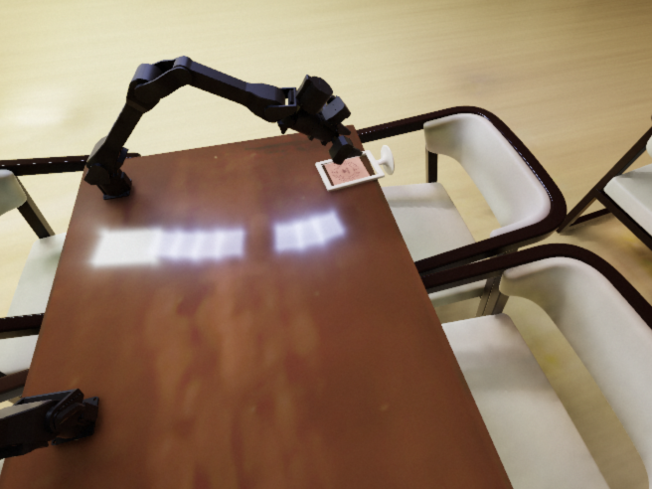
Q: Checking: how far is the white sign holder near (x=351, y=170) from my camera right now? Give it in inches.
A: 38.4
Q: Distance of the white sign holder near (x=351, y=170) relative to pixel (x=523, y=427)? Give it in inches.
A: 33.1
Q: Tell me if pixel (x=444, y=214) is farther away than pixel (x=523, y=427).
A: yes
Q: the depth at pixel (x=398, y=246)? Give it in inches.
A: 32.4
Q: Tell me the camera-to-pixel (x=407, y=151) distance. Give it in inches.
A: 86.4
